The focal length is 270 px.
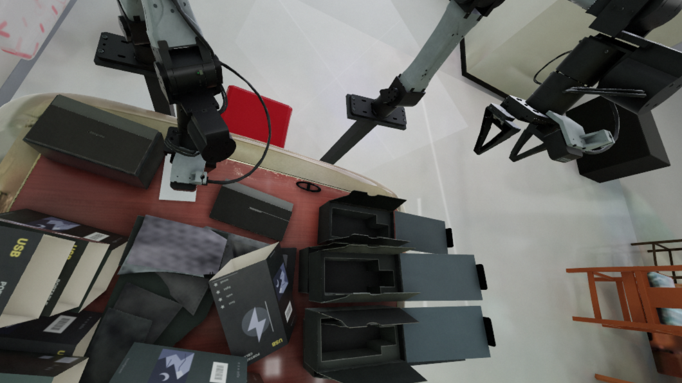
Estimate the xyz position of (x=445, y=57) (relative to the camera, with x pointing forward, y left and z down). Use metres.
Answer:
(0.654, -0.231, -0.309)

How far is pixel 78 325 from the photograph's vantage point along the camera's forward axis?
1.251 ft

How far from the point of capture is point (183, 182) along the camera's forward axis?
44.0cm

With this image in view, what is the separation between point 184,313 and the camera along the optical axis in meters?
0.456

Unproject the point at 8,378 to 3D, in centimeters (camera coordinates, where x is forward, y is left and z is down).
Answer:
(25.3, 37.8, 21.2)

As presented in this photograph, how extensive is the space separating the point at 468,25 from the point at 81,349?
949 millimetres

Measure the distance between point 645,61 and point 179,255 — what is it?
734 mm

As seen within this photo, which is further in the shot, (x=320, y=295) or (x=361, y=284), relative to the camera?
(x=361, y=284)

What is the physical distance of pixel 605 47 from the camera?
1.347ft

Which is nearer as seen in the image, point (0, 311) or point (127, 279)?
point (0, 311)

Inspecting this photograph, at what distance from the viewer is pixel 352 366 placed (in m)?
0.466

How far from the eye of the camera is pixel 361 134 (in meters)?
0.945

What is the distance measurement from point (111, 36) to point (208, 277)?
575mm

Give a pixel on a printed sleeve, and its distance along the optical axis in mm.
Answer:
(238, 292), 435 mm

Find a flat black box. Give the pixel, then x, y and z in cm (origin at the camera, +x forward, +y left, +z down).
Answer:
(248, 207), at (57.2, 21.6, 3.7)

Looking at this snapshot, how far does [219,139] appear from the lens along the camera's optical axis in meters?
0.384

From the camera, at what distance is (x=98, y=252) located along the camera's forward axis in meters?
0.393

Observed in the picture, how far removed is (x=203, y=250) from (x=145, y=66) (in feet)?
1.447

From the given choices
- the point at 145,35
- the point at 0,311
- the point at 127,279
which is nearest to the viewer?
the point at 0,311
